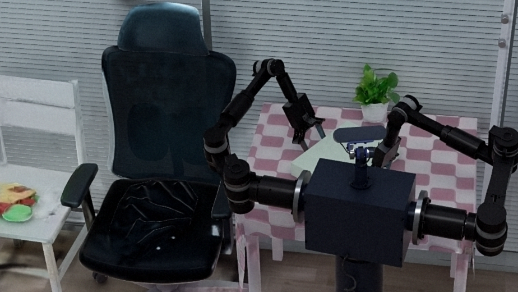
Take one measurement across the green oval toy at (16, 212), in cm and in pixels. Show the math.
True size ≈ 11.1 cm
Endpoints: (4, 212), (33, 212)
Size in the image = 33 − 4 = 29 px
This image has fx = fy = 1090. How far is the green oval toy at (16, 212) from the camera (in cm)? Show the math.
Depth = focal length × true size / size in the image = 1090 × 11.1 / 29 = 417.2 cm
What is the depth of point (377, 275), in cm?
342.8
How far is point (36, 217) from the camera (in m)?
4.257
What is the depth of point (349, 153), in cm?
324.0
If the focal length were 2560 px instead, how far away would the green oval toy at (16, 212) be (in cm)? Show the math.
Depth = focal length × true size / size in the image = 2560 × 11.1 / 29 = 979.9 cm
